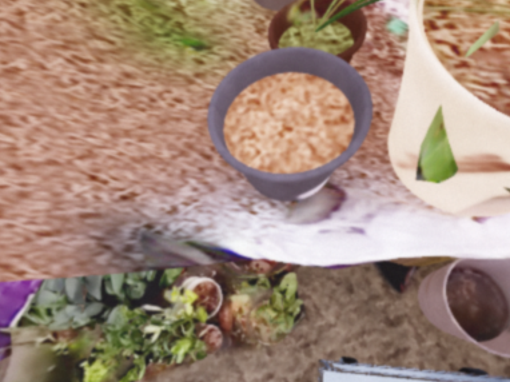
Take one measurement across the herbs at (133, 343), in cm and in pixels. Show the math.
Actual size ≈ 49.5 cm
Opposite edges: (75, 363), (206, 318)
Size in the image = √((206 − 75)² + (363 − 318)²) = 139 px
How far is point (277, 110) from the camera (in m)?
0.236
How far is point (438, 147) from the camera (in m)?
0.166
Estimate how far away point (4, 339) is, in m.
0.870
